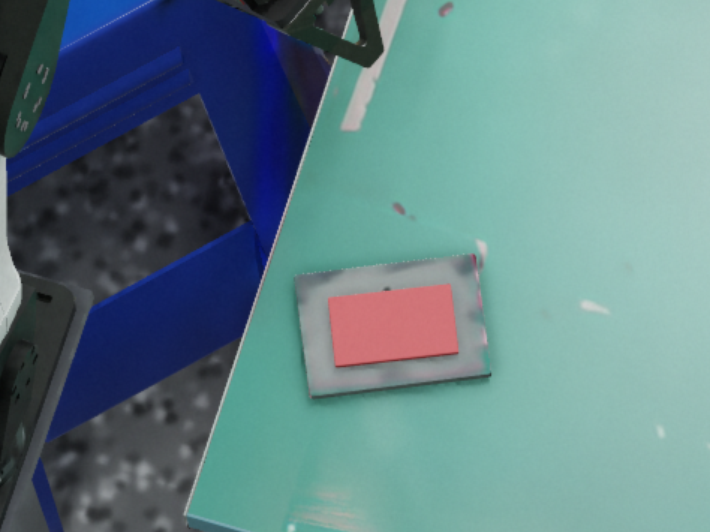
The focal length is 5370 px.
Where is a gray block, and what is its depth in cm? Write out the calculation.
Position in the image: (310, 292)
Endpoints: (302, 337), (483, 314)
Apparent size = √((483 - 302)² + (337 - 314)²) = 182 px
Actual size ≈ 10.0 cm
Depth = focal length · actual size / apparent size = 5370 · 10.0 / 182 = 295.1 cm
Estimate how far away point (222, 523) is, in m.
2.913
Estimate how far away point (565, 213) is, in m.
2.967
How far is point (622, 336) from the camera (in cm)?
293.9
